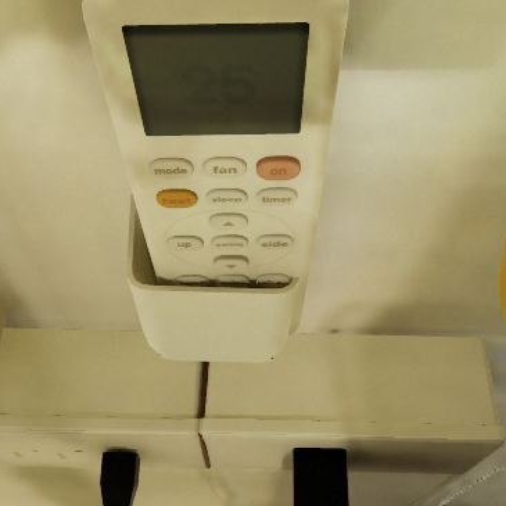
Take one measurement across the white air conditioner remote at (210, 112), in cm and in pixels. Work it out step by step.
Physical span ≈ 4.7 cm
Edges: (105, 97), (331, 131)
Apparent span = √((331 − 105)² + (131 − 97)²) = 229 px
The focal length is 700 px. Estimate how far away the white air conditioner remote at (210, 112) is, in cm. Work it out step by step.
Depth = focal length × physical span ÷ apparent span = 700 × 4.7 ÷ 229 = 14.4 cm
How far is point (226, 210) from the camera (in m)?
0.174
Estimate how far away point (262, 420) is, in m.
0.284
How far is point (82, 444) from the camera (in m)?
0.300
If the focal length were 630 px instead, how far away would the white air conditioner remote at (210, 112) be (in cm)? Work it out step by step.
Depth = focal length × physical span ÷ apparent span = 630 × 4.7 ÷ 229 = 12.9 cm
